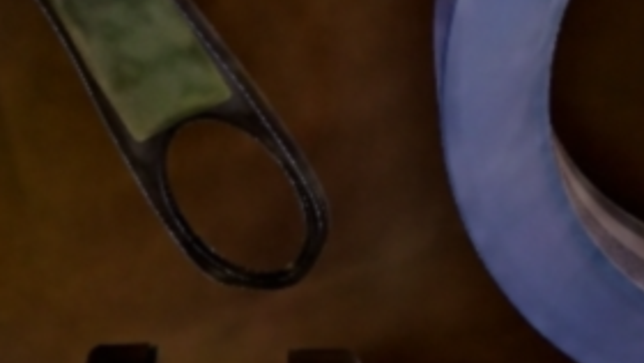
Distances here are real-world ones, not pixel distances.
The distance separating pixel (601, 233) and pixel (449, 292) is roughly 36 millimeters.
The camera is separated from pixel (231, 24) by 259 millimeters.
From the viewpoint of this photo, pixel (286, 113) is 265 millimeters away.
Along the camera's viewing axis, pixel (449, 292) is 278 millimeters out.
